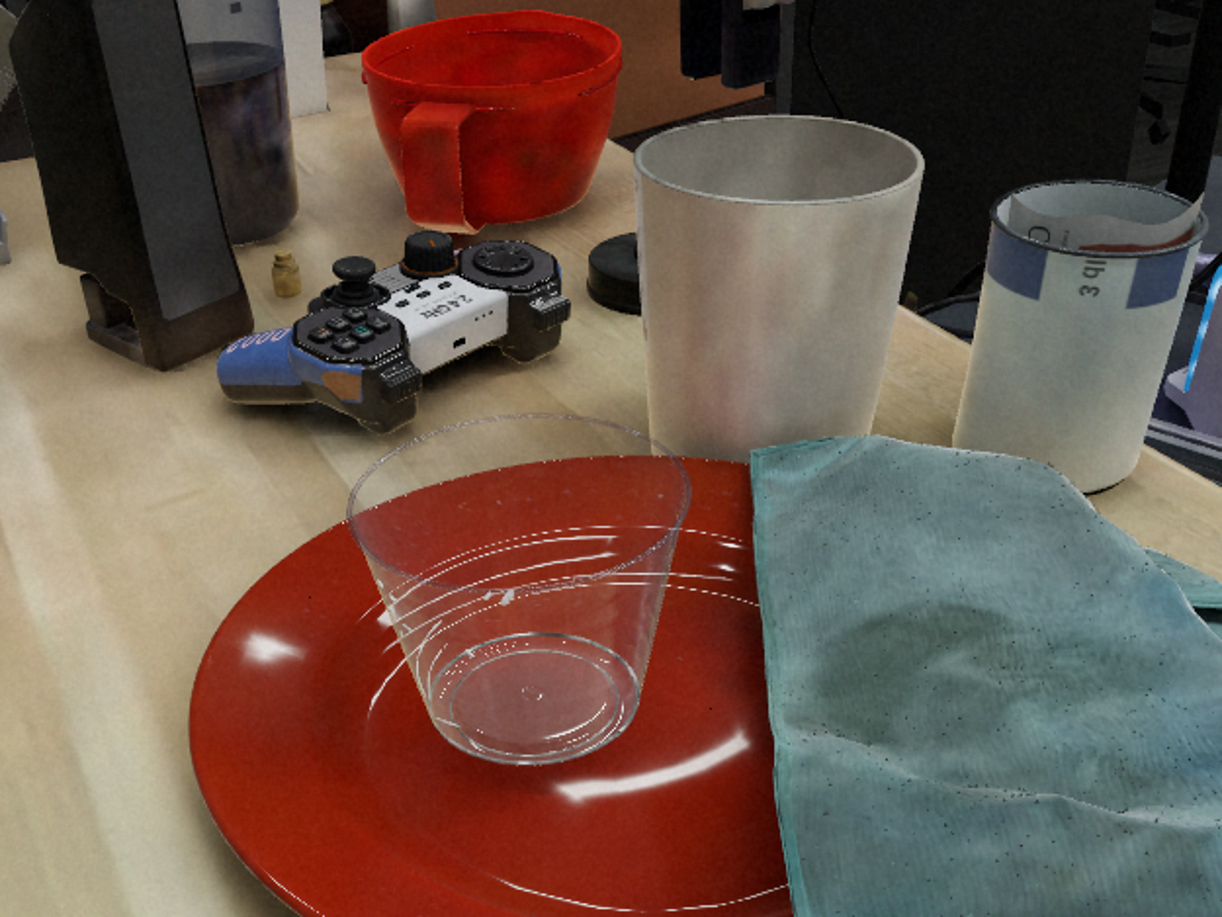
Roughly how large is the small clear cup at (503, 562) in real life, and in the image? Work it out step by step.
Actual size ≈ 10.1 cm
Edges: (455, 748), (542, 412)
Size in the image = √((542 - 455)² + (748 - 412)²) = 347 px
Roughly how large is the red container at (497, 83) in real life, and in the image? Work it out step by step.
Actual size ≈ 12.7 cm
Edges: (381, 144), (615, 89)
Size in the image = √((615 - 381)² + (144 - 89)²) = 240 px
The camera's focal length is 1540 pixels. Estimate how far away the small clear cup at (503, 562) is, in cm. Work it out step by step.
Depth = focal length · actual size / size in the image = 1540 · 10.1 / 347 = 44.8 cm
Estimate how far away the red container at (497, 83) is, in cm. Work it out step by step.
Depth = focal length · actual size / size in the image = 1540 · 12.7 / 240 = 81.5 cm
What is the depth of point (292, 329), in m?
0.632
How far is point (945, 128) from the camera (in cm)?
187.1
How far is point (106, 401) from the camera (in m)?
0.675
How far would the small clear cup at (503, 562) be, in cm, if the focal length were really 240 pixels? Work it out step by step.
Depth = focal length · actual size / size in the image = 240 · 10.1 / 347 = 7.0 cm
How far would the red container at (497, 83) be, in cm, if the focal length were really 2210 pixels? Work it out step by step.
Depth = focal length · actual size / size in the image = 2210 · 12.7 / 240 = 116.9 cm
